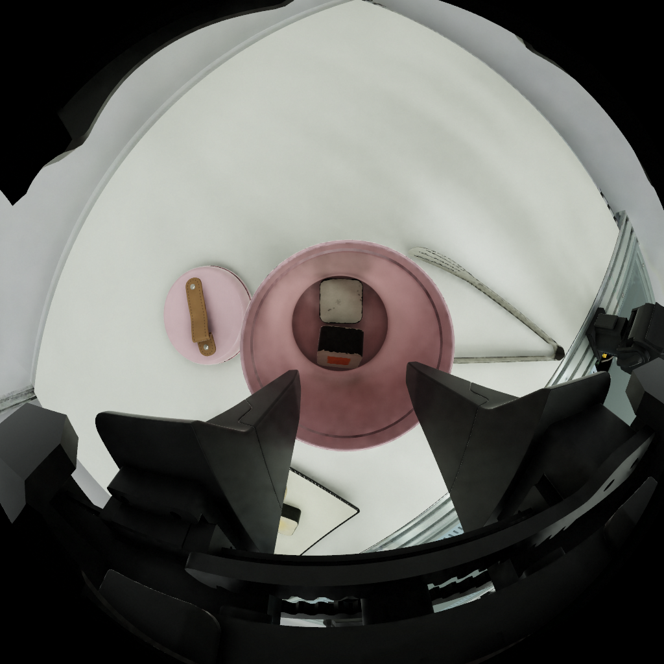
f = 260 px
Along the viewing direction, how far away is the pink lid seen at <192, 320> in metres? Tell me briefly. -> Around 0.24 meters.
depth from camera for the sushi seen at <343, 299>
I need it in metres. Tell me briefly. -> Somewhere near 0.23 meters.
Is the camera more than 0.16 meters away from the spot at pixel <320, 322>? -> Yes.
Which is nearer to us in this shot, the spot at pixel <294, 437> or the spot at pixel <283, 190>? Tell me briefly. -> The spot at pixel <294, 437> is in front.
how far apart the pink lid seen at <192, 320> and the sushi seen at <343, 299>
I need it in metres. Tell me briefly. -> Best guess: 0.16 meters.
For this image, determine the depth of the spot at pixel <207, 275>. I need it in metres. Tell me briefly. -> Somewhere near 0.24 meters.
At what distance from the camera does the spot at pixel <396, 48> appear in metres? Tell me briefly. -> I'd estimate 0.22 meters.
